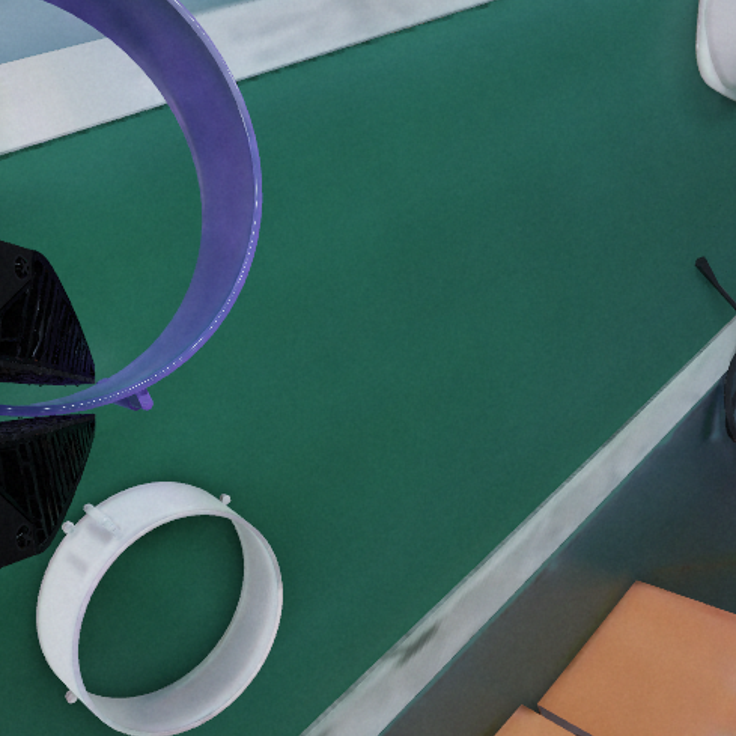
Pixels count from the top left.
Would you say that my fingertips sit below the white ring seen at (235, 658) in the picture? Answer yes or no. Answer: no
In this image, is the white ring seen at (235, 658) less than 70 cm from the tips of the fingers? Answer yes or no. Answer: yes
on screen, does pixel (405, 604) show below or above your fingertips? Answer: below
